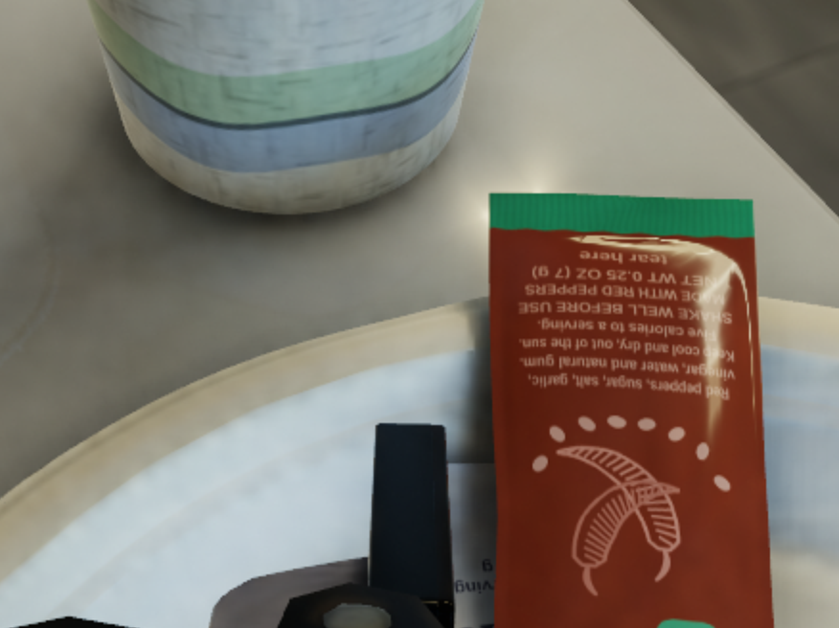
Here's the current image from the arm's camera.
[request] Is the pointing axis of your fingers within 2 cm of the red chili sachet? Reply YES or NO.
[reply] YES
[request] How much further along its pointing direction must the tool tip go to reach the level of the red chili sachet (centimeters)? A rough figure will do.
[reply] 5
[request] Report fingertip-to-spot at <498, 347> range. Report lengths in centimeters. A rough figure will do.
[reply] 6
